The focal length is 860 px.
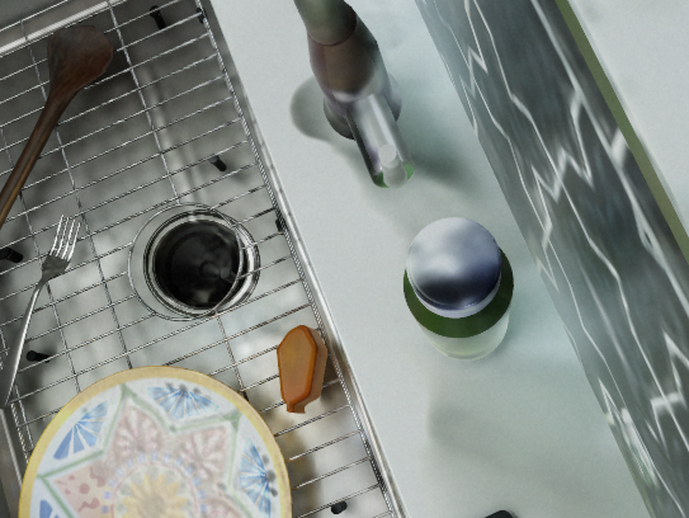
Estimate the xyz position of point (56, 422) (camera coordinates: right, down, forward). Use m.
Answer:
(-0.279, 0.158, 0.838)

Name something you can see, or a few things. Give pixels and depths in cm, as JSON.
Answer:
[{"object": "wooden spoon", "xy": [85, 43], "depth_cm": 92.6}, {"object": "orange block", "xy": [297, 361], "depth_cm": 77.5}, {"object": "sink rack", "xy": [220, 165], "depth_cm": 89.6}, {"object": "fork", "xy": [0, 396], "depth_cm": 86.5}]

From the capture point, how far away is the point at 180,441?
81.9cm

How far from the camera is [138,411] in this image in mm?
831

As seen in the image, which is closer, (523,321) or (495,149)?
(495,149)

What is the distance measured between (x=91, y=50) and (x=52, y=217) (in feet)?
0.60

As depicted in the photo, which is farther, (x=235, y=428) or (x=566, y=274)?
(x=235, y=428)

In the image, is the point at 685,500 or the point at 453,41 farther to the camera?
the point at 453,41

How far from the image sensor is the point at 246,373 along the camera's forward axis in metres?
0.86

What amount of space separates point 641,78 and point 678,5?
26mm

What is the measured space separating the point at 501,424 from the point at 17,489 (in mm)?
548

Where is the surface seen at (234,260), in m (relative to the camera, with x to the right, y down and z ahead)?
(-0.117, 0.002, 0.914)

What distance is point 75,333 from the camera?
904 mm

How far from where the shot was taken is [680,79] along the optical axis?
0.831ft

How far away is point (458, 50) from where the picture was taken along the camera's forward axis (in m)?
0.53

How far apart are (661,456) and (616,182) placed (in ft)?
0.61

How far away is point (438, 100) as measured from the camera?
0.63 metres

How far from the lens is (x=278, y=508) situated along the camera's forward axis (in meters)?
0.78
